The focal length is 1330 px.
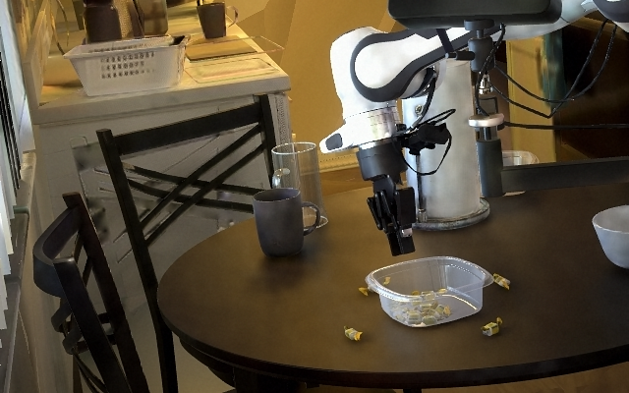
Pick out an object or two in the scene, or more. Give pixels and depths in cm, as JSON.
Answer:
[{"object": "chair", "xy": [73, 298], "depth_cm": 204.9}, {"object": "mug", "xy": [277, 239], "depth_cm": 236.8}, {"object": "clear plastic bowl", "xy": [464, 283], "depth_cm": 206.8}]

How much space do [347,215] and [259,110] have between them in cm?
69.8

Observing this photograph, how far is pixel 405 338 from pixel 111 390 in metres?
0.493

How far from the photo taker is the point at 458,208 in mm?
2462

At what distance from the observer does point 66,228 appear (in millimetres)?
2396

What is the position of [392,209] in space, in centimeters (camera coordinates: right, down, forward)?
(12.1, 2.1, 206.9)

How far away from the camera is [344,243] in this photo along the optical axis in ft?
7.977

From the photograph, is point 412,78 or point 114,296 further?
point 114,296

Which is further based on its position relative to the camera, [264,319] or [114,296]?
[114,296]

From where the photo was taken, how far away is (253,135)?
323.8cm

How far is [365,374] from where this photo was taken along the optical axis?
1.834 m

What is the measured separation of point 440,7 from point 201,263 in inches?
45.22

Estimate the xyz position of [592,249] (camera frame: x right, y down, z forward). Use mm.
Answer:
(465, 88, 2232)

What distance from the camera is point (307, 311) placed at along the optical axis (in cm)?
209.7

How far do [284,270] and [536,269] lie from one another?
43.9 cm

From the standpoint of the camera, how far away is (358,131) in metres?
2.065

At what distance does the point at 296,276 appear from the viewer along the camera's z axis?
227.6 cm

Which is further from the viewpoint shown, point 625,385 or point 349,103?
point 625,385
